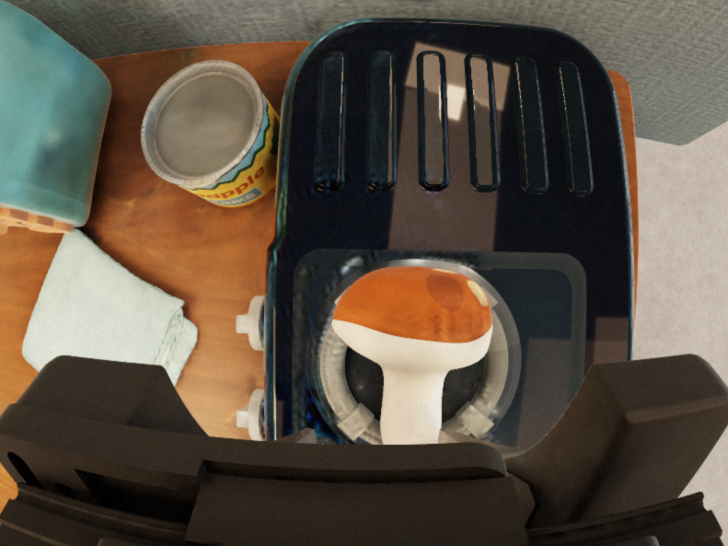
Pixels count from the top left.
The camera sees the point at (563, 113) at a depth of 0.186 meters.
Measured point to point, the point at (25, 235) and the point at (615, 196) are 0.383 meters apart.
The distance between the camera and the point at (252, 64) comes out to 0.256 meters.
The distance between the camera and the point at (564, 180) comes out to 0.186 meters.
